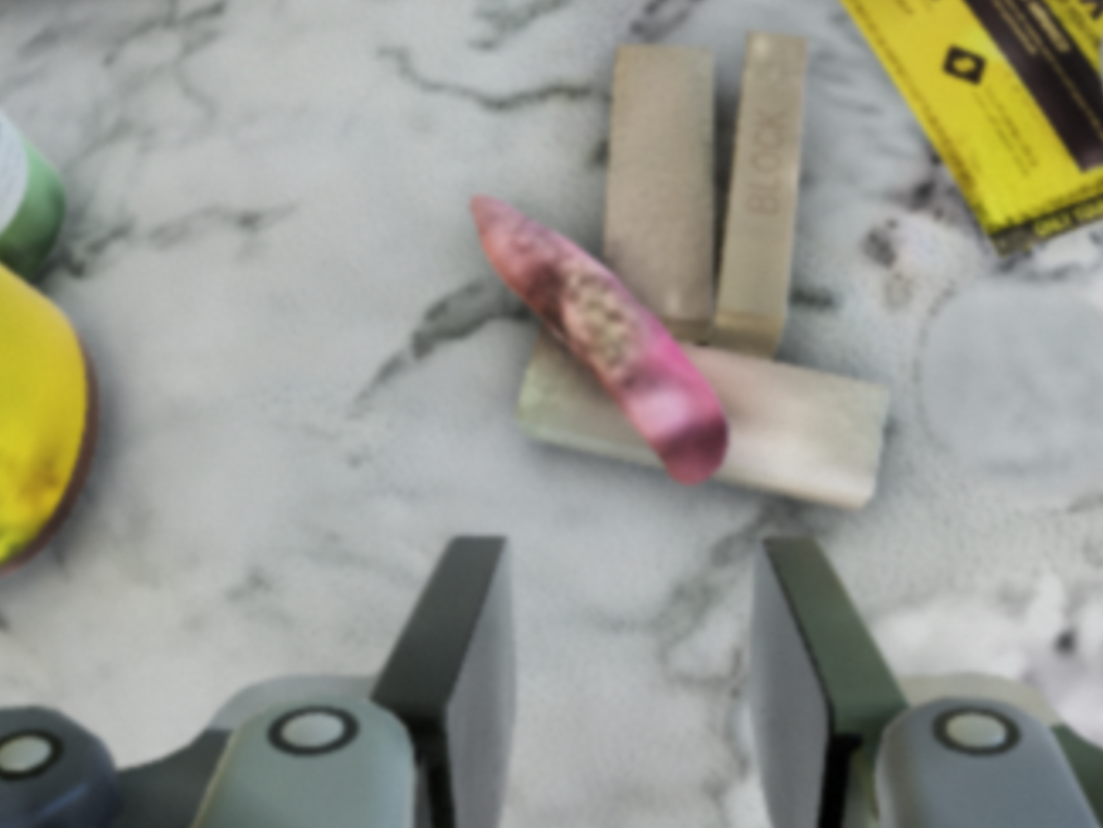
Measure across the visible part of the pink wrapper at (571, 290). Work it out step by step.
Physical size ≈ 7.7 cm
Opposite edges: (491, 196), (721, 464)
Apparent size = √((721 − 491)² + (464 − 196)²) = 353 px
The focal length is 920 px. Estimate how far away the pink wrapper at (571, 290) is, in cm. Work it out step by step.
Depth = focal length × physical size / apparent size = 920 × 7.7 / 353 = 20.1 cm
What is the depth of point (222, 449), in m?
0.207
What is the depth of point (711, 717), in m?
0.182
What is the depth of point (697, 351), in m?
0.194
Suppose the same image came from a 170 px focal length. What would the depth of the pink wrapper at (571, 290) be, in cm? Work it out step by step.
Depth = focal length × physical size / apparent size = 170 × 7.7 / 353 = 3.7 cm
